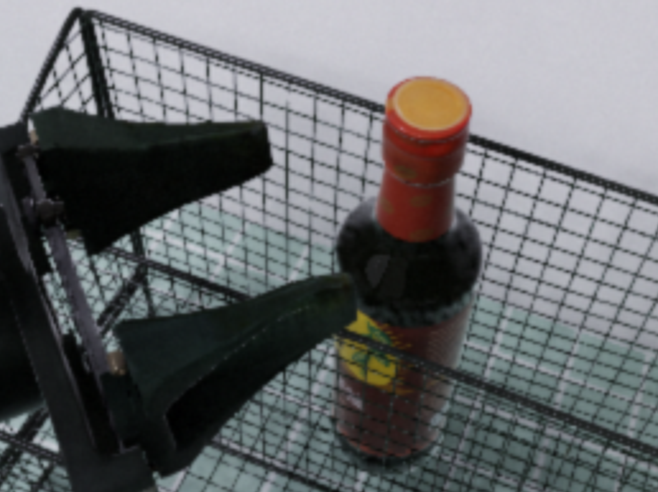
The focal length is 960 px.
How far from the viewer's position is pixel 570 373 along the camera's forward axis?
599 mm

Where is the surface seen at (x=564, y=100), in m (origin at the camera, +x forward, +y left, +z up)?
(0.485, -0.121, 0.075)

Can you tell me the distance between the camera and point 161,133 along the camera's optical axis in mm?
324

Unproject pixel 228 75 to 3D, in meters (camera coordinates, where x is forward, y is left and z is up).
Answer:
(0.568, 0.057, 0.099)

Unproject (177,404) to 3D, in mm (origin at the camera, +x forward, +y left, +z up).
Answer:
(291, 44, -47)

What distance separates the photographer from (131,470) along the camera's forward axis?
0.841 feet

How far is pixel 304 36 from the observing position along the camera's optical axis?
20.56 inches

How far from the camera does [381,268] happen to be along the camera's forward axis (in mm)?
382

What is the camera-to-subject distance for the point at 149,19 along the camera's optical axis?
558 millimetres

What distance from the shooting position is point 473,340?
2.012 ft

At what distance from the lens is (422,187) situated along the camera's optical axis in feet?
1.152

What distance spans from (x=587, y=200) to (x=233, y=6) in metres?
0.222

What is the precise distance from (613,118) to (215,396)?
0.928 ft

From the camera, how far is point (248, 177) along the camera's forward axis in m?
0.346
